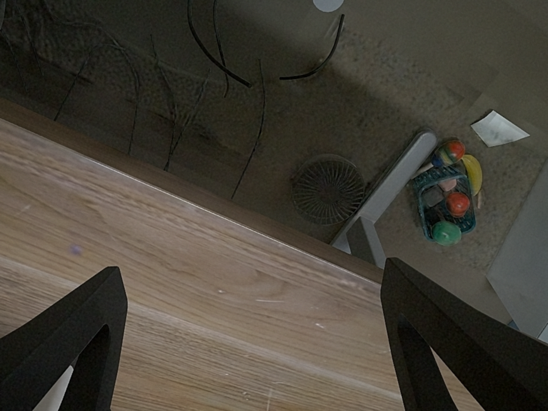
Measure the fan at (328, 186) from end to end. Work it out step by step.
Actual size ≈ 21.2 cm
Edges: (311, 223), (343, 157)
Apparent size = √((343 - 311)² + (223 - 157)²) = 73 px
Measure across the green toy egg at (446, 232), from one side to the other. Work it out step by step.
Actual size ≈ 7.1 cm
Edges: (446, 221), (446, 245)
Apparent size = 245 - 221 = 24 px
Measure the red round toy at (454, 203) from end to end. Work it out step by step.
Actual size ≈ 6.4 cm
Edges: (445, 203), (469, 203)
Apparent size = 469 - 445 = 24 px
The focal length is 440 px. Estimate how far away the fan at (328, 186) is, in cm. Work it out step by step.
Depth = focal length × actual size / apparent size = 440 × 21.2 / 73 = 127.8 cm
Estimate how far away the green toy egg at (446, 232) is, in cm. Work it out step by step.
Depth = focal length × actual size / apparent size = 440 × 7.1 / 24 = 130.2 cm
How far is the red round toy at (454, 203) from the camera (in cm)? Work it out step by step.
Depth = focal length × actual size / apparent size = 440 × 6.4 / 24 = 117.3 cm
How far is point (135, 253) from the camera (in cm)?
32.8
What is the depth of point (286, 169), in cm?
128.7
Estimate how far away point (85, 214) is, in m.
0.307
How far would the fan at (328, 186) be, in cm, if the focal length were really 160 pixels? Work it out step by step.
Depth = focal length × actual size / apparent size = 160 × 21.2 / 73 = 46.5 cm
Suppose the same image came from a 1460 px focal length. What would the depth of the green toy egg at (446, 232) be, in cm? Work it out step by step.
Depth = focal length × actual size / apparent size = 1460 × 7.1 / 24 = 431.9 cm
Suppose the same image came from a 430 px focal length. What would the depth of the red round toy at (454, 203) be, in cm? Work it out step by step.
Depth = focal length × actual size / apparent size = 430 × 6.4 / 24 = 114.7 cm
